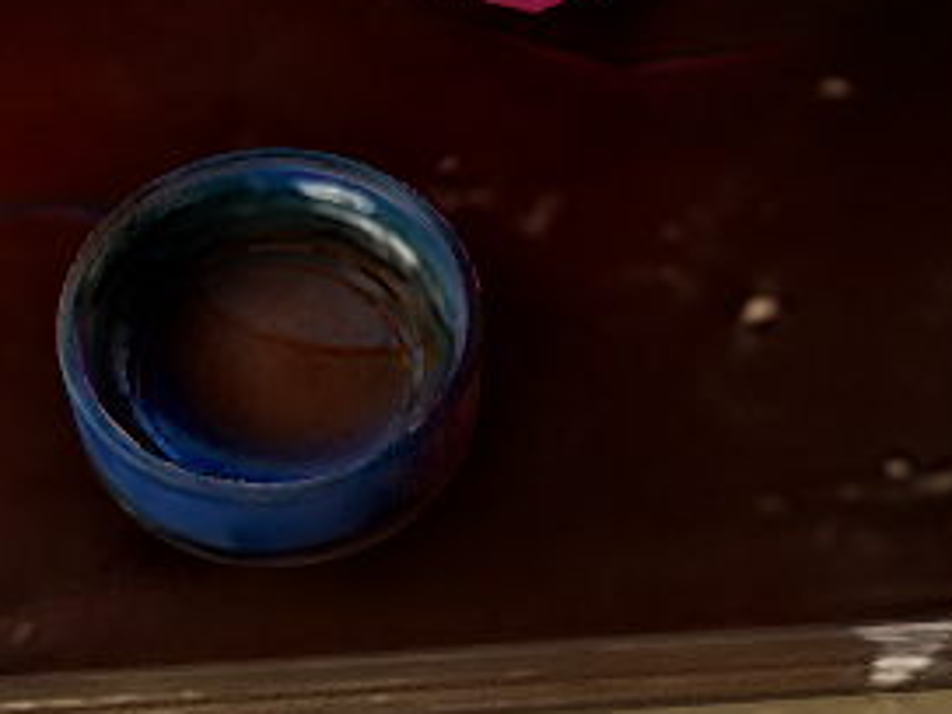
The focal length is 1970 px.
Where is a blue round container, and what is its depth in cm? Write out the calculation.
Position in the image: (306, 281)
Edge pixels: (59, 358), (483, 358)
Apparent span = 483 - 59 = 424 px
Real span ~ 4.2 cm
Depth = focal length * real span / apparent span = 1970 * 4.2 / 424 = 19.5 cm
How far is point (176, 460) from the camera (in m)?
0.199
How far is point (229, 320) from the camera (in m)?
0.211
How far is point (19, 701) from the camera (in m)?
0.199
